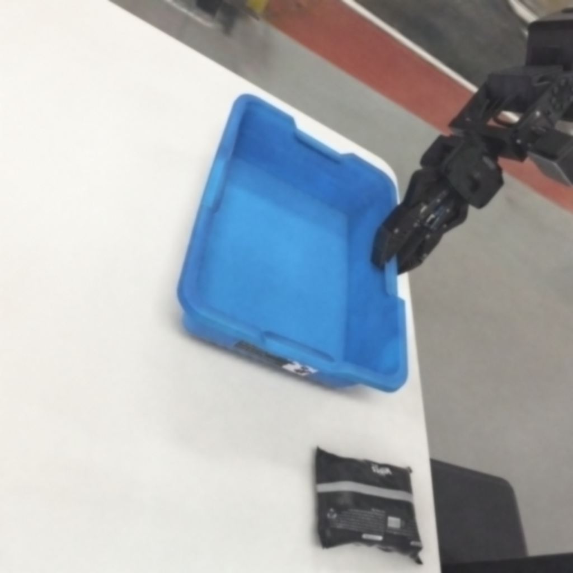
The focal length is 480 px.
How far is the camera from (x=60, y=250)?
0.432 metres

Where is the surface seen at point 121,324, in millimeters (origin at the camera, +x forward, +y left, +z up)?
(427, 147, -34)

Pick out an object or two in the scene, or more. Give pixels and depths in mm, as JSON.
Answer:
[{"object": "black pouch", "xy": [366, 517], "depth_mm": 425}, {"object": "blue bin", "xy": [295, 207], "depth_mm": 629}]

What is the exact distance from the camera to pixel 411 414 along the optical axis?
556 millimetres

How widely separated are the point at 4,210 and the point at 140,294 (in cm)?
13.7

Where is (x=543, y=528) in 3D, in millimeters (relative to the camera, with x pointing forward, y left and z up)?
(1693, -907, -854)

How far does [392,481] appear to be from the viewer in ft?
1.503

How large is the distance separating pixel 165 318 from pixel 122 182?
16.1cm

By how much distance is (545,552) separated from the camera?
164.1cm

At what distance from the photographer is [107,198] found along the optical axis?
19.16 inches

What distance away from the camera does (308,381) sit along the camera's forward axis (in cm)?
50.3

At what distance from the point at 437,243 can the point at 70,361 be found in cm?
41.4

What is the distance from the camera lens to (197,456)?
40.5 cm

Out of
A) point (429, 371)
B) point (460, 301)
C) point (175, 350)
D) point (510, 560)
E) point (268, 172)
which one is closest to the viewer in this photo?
point (175, 350)

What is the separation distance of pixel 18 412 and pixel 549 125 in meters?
0.559

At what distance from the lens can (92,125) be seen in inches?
20.59

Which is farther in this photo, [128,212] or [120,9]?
[120,9]

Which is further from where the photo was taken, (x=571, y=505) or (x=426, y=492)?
(x=571, y=505)
